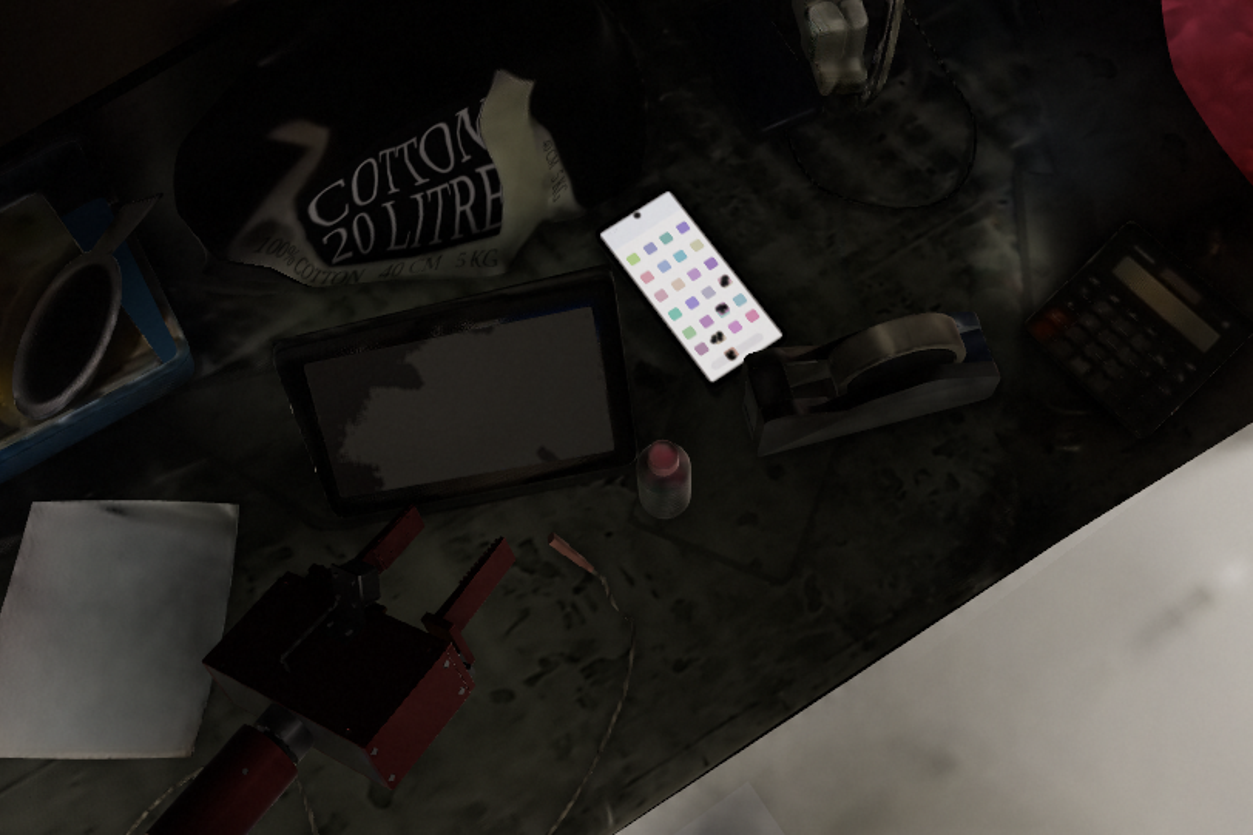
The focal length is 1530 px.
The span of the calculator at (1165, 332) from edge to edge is 12.9cm.
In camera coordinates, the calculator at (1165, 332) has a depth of 120.4cm.
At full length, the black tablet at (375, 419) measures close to 24.9cm.
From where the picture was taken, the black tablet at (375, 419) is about 114.9cm away.
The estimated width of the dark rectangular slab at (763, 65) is 6.5cm.
